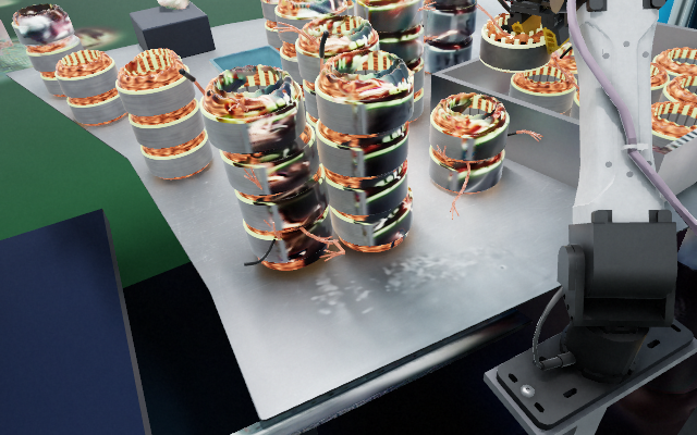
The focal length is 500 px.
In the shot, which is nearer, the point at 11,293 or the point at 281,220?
the point at 281,220

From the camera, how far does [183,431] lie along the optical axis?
124.5cm

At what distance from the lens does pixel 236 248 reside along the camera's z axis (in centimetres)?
70.3

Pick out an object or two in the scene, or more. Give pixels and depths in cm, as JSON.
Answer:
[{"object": "copper wound grey stator", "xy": [524, 50], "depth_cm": 75.9}]

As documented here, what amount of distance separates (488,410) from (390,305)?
783 millimetres

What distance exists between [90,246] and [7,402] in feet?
1.630

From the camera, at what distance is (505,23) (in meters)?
0.819

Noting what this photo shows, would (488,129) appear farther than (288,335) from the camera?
Yes

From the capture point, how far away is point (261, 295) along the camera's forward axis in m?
0.630

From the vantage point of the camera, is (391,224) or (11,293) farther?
(11,293)

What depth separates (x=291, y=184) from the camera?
568 millimetres

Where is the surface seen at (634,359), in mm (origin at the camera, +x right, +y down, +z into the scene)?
(266, 132, 466)

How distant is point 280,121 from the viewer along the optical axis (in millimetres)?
526

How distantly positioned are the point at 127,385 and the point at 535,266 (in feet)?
2.923

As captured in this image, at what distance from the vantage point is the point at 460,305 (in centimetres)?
59.4

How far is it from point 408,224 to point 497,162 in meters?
0.178

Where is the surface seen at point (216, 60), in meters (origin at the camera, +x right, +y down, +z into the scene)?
(-0.277, -0.330, 1.052)

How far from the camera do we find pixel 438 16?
1.005 m
